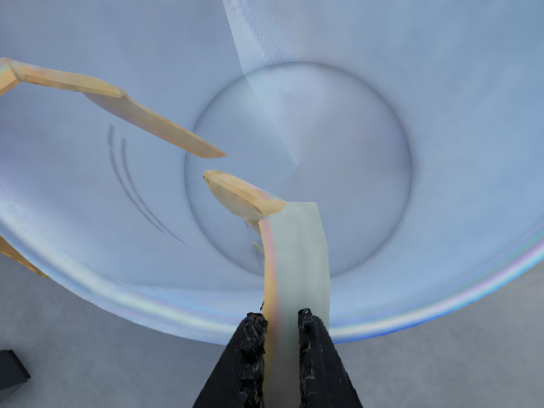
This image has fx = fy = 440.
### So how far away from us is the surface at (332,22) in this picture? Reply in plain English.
Roughly 45.1 cm from the viewpoint.

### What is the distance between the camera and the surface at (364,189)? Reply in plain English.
Looks like 49.7 cm.

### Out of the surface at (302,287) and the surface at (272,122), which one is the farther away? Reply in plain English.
That's the surface at (272,122).

